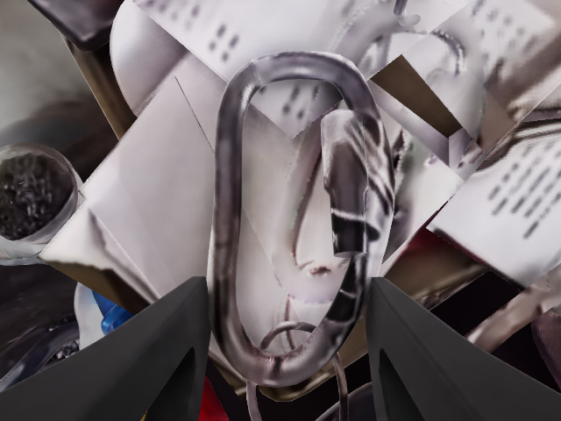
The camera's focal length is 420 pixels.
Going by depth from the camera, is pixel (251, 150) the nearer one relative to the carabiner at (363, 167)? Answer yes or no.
No.
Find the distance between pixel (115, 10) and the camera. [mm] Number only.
132
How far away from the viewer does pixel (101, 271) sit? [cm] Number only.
11.8
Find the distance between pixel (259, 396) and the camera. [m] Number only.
0.211
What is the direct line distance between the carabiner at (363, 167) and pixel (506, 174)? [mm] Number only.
42
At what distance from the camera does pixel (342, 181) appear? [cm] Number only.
8.9
